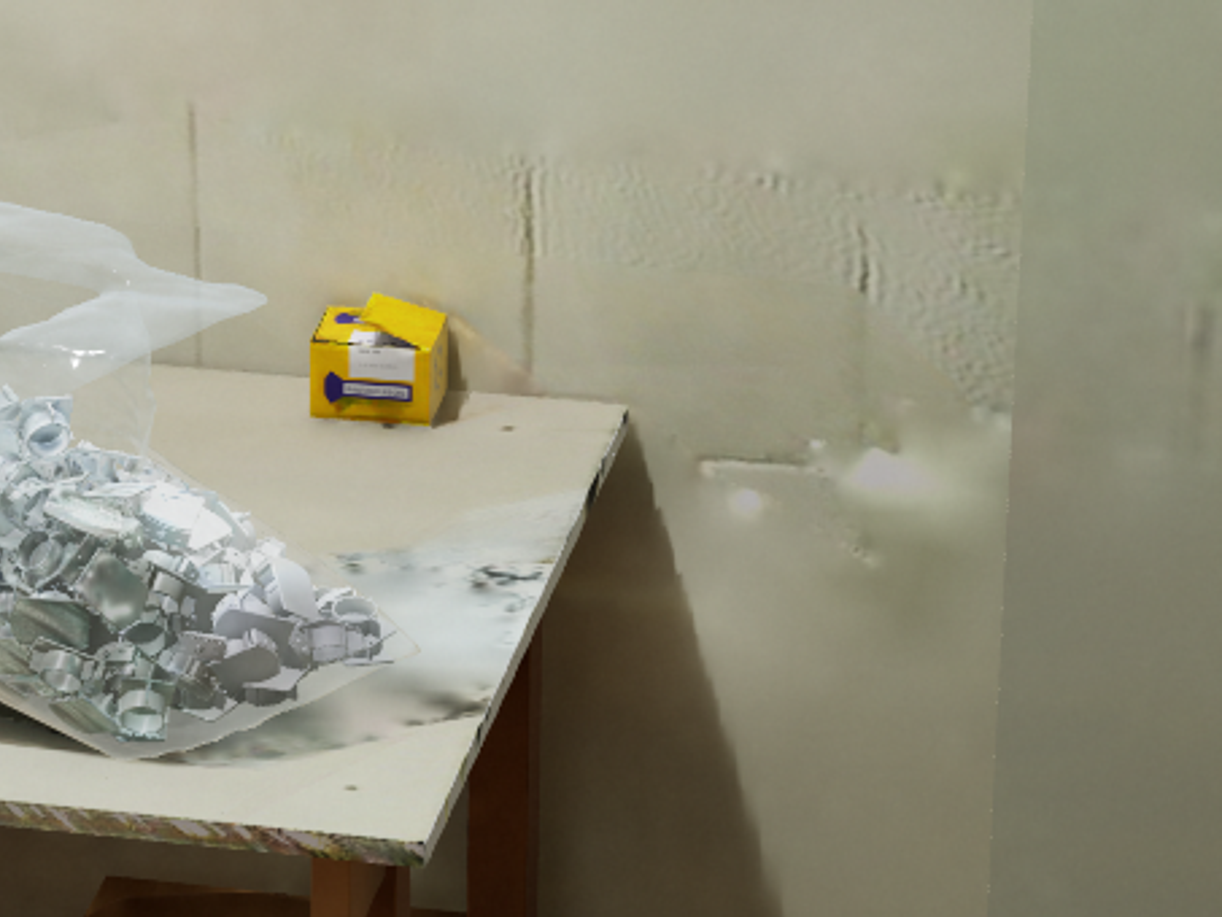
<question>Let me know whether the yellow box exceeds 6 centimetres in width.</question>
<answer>Yes.</answer>
